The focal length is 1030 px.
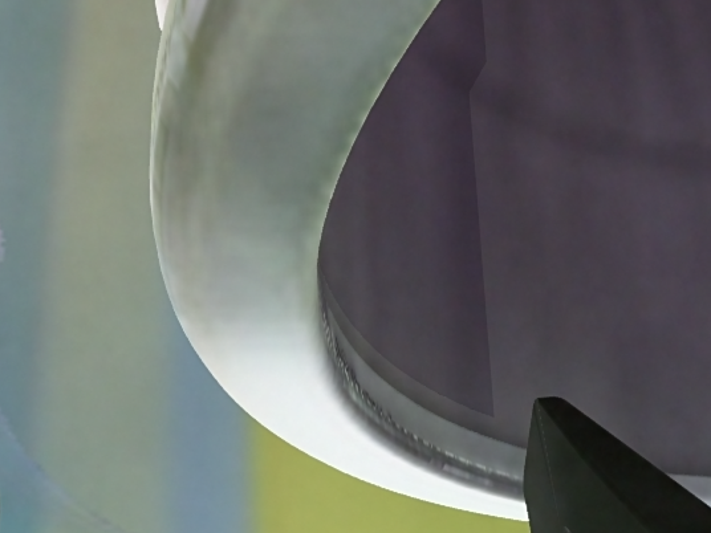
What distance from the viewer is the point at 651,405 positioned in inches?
8.36

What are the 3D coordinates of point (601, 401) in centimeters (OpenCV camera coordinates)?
(4.8, 2.6, 20.6)

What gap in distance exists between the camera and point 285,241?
0.295 feet

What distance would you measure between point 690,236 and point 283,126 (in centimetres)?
17.9

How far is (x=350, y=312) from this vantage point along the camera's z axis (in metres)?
0.142

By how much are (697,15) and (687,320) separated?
0.080m

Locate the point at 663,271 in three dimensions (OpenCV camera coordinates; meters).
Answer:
(0.067, 0.001, 0.228)

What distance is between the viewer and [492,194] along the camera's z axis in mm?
205

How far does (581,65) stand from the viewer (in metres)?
0.234

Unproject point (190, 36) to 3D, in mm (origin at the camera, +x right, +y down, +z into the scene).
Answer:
(-11, -15, 66)

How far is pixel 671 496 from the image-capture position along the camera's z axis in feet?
0.294

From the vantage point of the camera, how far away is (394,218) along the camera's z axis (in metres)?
0.169

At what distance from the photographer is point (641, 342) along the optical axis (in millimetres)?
217

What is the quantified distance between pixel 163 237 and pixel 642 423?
0.473 feet

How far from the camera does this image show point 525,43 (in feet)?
0.734
